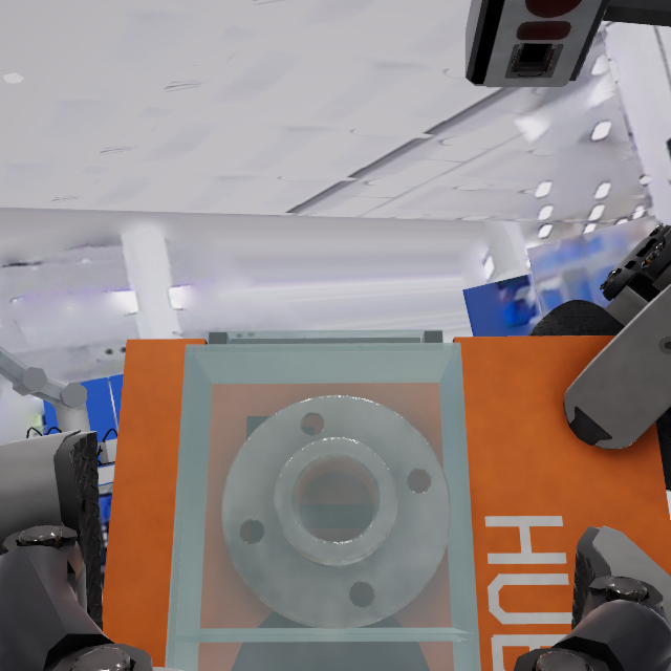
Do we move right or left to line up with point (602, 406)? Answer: right
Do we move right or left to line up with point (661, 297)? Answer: right
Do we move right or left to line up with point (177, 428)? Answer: left
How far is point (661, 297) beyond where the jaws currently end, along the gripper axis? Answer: 40 millimeters
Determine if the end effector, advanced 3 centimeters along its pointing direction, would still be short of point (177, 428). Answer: yes
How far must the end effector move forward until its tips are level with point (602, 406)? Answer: 43 millimeters
